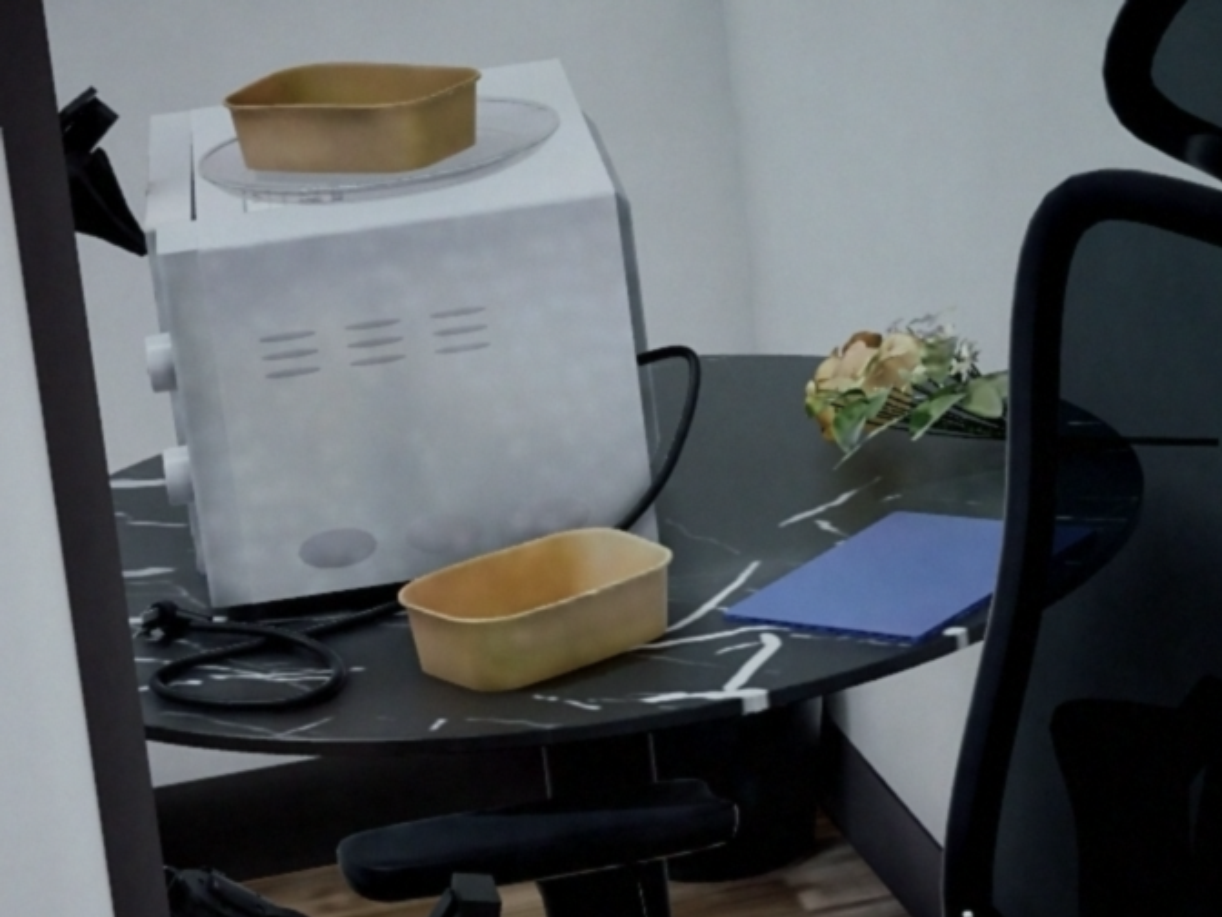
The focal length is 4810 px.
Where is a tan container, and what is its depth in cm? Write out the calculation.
Location: (531, 586)
Opposite edges: (416, 647), (667, 570)
Size in pixels = √((667 − 416)² + (647 − 570)²) = 263 px
Physical size ≈ 16.4 cm
Depth = focal length × physical size / size in pixels = 4810 × 16.4 / 263 = 299.9 cm
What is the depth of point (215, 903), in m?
2.611
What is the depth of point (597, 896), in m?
2.912
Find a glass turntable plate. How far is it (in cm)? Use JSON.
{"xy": [502, 117], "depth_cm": 328.2}
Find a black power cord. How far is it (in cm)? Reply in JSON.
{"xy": [168, 612], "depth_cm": 313.0}
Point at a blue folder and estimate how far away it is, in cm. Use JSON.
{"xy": [884, 601], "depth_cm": 303.7}
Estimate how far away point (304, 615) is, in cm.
315.0
